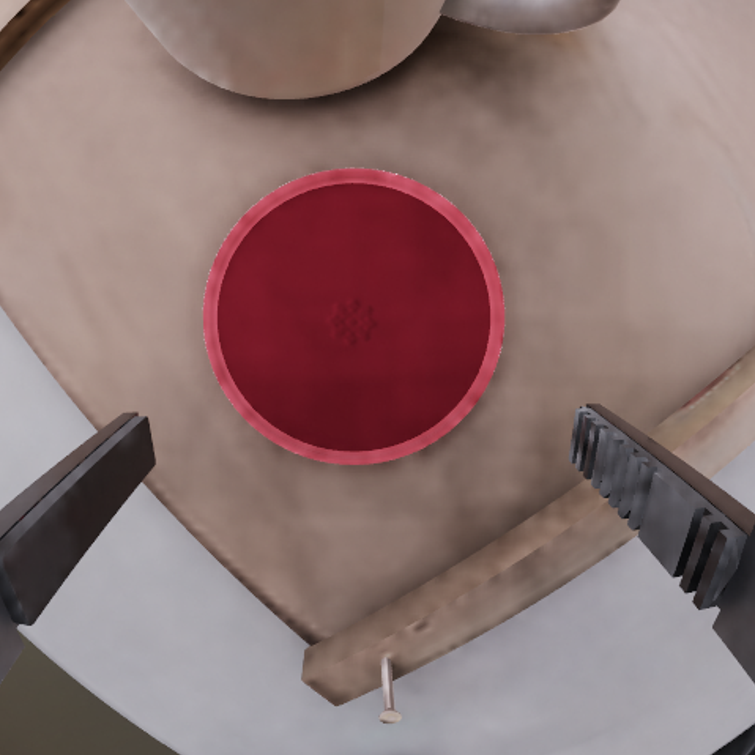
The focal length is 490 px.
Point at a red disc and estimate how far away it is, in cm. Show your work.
Location: (383, 303)
Edge pixels: (203, 316), (503, 316)
Size in pixels = 503 - 203 = 300 px
Physical size ≈ 9.1 cm
Depth = focal length * physical size / size in pixels = 490 * 9.1 / 300 = 14.9 cm
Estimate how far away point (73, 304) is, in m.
0.141
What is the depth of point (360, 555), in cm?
17.6
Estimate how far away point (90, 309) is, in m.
0.142
